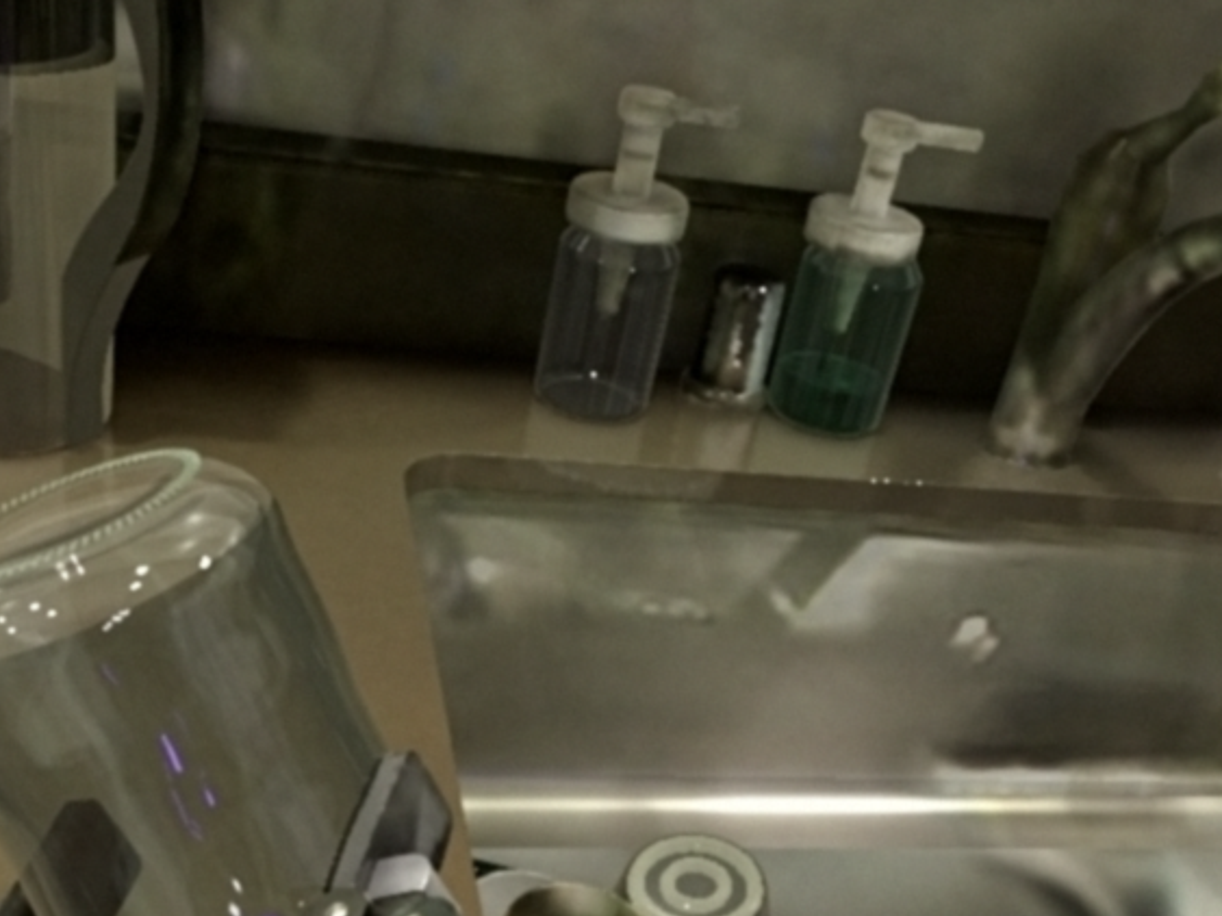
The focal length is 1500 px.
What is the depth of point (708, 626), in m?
0.835
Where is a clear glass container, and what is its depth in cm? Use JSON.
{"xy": [135, 808], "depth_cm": 25.8}
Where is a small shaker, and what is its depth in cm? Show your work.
Pixel: (715, 361)
Edge pixels: (719, 410), (748, 262)
Span in pixels = √((748 - 719)² + (410 - 262)²) = 151 px
True span ≈ 8.0 cm
Distance = focal length × true span / span in pixels = 1500 × 8.0 / 151 = 79.5 cm
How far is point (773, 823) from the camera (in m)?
0.894
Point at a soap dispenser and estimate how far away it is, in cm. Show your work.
Pixel: (626, 317)
Edge pixels: (570, 414), (673, 95)
Span in pixels = √((673 - 570)² + (414 - 95)²) = 335 px
True span ≈ 16.4 cm
Distance = focal length × true span / span in pixels = 1500 × 16.4 / 335 = 73.4 cm
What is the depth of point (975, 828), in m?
0.925
